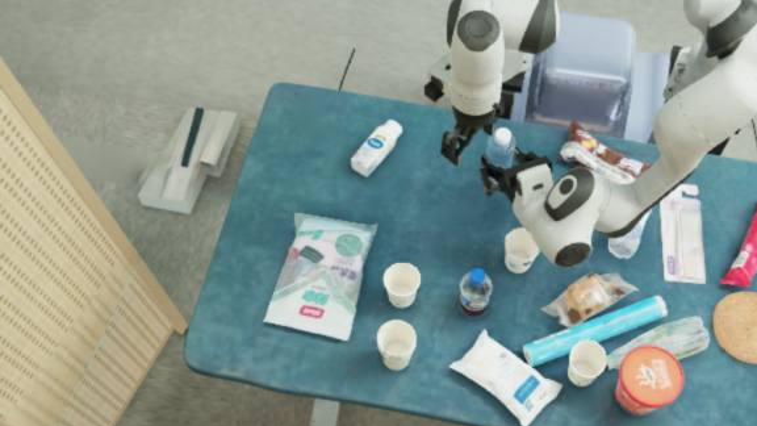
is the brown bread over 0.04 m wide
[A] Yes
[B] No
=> A
